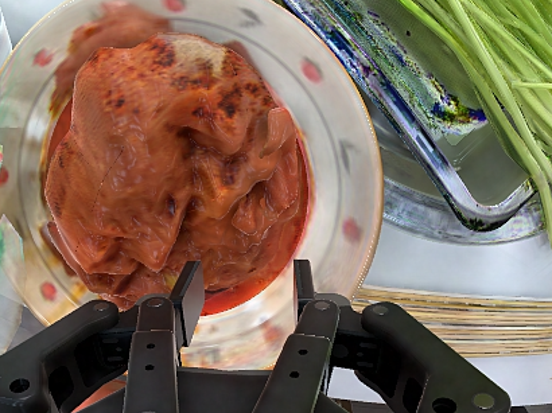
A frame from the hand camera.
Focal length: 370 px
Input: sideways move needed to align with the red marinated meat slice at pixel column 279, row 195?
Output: right by 1.4cm
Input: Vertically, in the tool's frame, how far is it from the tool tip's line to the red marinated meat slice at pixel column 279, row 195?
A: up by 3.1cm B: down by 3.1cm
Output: A
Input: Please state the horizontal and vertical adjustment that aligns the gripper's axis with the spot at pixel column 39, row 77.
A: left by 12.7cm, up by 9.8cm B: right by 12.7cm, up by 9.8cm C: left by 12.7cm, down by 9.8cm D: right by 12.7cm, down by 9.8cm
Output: A
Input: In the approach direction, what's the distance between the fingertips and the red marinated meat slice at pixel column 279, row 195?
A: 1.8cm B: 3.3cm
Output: B
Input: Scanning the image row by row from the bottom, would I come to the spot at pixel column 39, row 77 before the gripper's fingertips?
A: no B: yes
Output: A
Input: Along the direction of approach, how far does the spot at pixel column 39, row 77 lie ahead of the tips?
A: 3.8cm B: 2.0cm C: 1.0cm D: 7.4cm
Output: A
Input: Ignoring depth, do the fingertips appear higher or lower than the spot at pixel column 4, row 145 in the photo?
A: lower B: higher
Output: A
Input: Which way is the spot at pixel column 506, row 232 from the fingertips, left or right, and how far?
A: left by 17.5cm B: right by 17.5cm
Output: B
